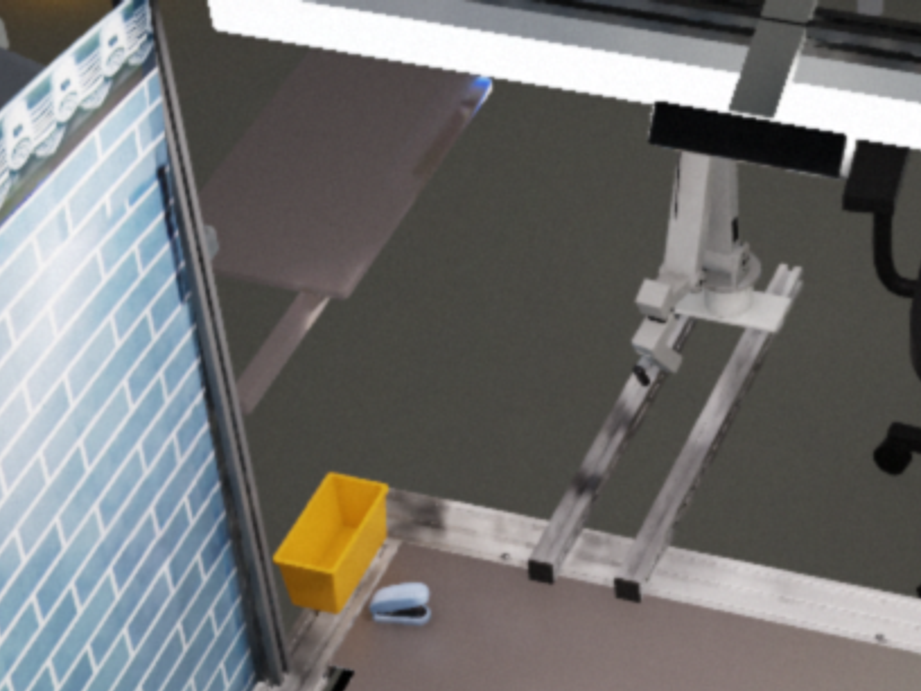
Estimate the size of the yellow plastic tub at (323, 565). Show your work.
True size ≈ 16.6 cm
Opposite edges: (294, 604), (370, 481)
Size in pixels = √((370 - 294)² + (604 - 481)²) = 145 px
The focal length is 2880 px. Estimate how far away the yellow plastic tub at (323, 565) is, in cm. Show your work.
Depth = focal length × true size / size in pixels = 2880 × 16.6 / 145 = 329.7 cm
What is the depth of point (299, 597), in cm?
322.0
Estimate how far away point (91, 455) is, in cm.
266.4
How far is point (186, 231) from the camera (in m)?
2.72
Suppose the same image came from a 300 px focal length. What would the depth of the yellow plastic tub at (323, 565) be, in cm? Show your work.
Depth = focal length × true size / size in pixels = 300 × 16.6 / 145 = 34.3 cm
